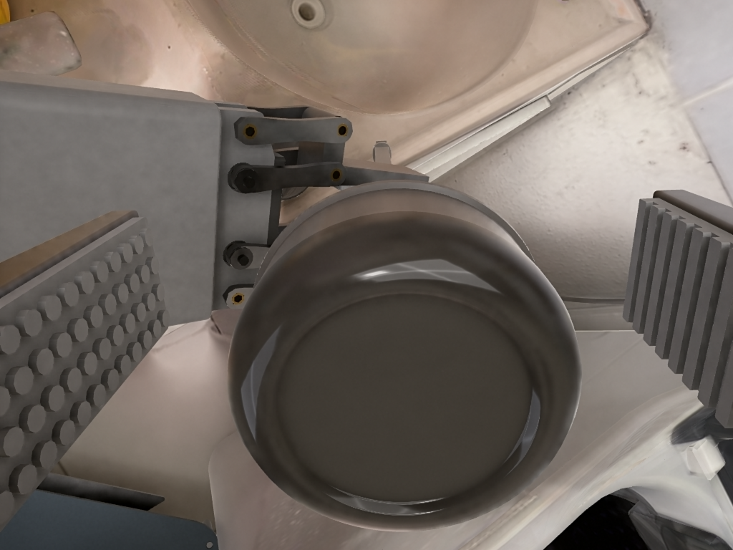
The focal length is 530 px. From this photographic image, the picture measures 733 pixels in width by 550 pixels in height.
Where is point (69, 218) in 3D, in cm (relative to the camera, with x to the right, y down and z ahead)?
(-10.3, -2.0, 18.4)

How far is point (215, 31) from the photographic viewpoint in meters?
0.67

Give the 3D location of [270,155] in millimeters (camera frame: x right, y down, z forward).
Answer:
(-41, -51, 227)

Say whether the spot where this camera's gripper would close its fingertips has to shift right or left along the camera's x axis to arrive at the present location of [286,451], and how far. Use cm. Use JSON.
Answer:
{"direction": "left", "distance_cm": 2.4}

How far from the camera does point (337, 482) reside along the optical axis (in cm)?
13.2

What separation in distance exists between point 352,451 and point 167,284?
0.12 metres

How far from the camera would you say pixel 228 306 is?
0.789ft

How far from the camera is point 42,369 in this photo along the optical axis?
6.2 cm

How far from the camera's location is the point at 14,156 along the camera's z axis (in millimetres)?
167

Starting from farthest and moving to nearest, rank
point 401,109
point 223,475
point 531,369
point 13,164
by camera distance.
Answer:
point 223,475, point 401,109, point 13,164, point 531,369

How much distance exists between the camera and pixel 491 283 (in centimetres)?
10.9

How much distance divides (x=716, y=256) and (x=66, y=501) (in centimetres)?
111.8

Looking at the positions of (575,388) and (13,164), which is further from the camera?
(13,164)

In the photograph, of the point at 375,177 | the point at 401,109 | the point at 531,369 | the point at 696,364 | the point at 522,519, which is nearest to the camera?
the point at 696,364

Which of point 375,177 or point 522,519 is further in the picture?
point 522,519

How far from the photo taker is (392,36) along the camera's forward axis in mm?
797

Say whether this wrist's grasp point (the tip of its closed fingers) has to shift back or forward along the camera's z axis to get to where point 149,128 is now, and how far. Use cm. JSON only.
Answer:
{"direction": "forward", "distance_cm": 8.1}

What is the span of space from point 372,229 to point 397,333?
2.4 cm

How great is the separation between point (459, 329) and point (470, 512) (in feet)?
0.17

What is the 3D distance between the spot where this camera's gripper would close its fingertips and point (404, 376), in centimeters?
3.3

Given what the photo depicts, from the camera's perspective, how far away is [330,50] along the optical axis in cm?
78.5

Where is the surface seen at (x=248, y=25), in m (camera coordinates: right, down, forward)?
(-0.165, -0.347, 0.736)

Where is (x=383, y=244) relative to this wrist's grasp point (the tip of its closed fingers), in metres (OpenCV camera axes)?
(-0.001, 0.000, 0.002)

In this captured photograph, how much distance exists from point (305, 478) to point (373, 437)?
19 millimetres

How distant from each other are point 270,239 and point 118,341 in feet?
0.55

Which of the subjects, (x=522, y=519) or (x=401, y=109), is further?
(x=401, y=109)

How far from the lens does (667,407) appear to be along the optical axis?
1.602 feet
